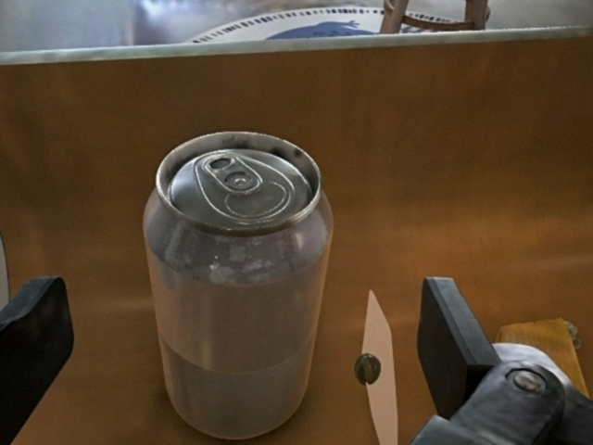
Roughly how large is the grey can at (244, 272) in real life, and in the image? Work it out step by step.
Real size ≈ 12.4 cm
Edge pixels: (224, 132), (268, 431)
Apparent size = sqrt((268 - 224)^2 + (431 - 132)^2) = 302 px
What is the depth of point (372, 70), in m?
0.247
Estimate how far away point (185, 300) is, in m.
0.174
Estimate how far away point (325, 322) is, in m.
0.285
